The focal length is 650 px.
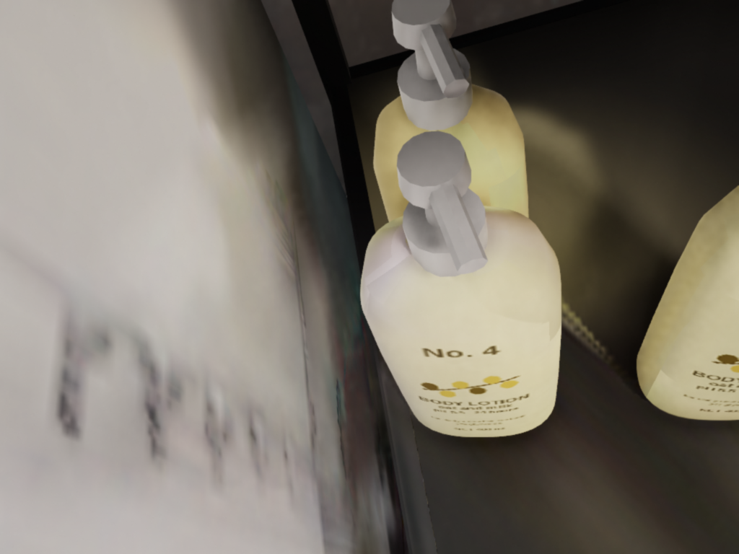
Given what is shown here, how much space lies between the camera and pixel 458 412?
29.2 cm

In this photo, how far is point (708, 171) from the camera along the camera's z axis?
381mm

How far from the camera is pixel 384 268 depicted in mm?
214

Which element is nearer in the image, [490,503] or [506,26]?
[490,503]

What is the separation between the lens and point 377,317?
8.83 inches

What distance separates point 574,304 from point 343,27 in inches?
13.38

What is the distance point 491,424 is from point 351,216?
6.78 inches

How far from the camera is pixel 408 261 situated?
0.21 metres

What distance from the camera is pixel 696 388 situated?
0.907 ft

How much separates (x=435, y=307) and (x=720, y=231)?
92 mm

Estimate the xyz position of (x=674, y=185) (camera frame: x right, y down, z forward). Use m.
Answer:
(0.178, -0.054, 0.382)

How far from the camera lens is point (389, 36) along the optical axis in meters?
0.58

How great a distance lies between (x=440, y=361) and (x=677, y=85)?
0.29m

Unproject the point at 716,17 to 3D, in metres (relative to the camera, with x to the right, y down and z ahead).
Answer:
(0.228, -0.171, 0.431)

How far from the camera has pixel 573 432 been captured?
33.1cm

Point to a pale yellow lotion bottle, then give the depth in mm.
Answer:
(486, 320), 210 mm

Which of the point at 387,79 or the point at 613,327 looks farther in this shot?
the point at 387,79

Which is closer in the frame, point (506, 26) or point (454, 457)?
point (454, 457)
